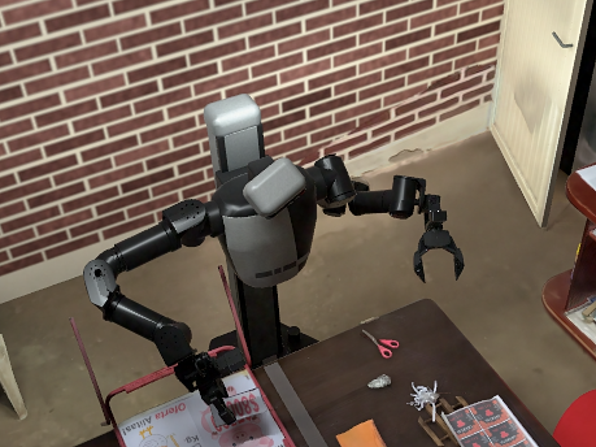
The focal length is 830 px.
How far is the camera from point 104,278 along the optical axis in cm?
215.6

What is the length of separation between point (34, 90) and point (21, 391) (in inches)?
50.58

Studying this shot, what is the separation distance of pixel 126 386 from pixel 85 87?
1.420 metres

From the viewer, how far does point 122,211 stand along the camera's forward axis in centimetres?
390.4

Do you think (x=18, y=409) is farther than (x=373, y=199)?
Yes

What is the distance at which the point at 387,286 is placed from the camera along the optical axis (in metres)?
3.889

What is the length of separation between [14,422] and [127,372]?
19.81 inches

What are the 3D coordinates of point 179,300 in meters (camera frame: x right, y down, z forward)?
(-0.555, 0.362, 3.876)

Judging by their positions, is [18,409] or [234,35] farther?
[234,35]

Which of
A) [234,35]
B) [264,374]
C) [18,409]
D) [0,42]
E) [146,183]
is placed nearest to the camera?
[264,374]

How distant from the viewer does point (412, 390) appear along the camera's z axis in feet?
8.300

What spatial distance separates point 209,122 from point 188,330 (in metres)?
0.605

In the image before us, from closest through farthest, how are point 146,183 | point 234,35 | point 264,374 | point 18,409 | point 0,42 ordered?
point 264,374 < point 0,42 < point 18,409 < point 234,35 < point 146,183

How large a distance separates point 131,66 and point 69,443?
1.570 m

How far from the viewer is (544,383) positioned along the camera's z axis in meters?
3.455

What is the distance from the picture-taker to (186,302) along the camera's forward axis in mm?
3868

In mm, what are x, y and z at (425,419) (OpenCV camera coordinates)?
(371, 571, 2454)

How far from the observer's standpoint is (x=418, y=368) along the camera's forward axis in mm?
2589

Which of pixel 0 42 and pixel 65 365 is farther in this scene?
pixel 65 365

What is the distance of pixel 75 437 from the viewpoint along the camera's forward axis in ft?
10.981

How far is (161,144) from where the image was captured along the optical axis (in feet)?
12.382

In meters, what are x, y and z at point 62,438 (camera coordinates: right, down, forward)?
(-0.954, 0.872, 3.345)

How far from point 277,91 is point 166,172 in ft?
2.112
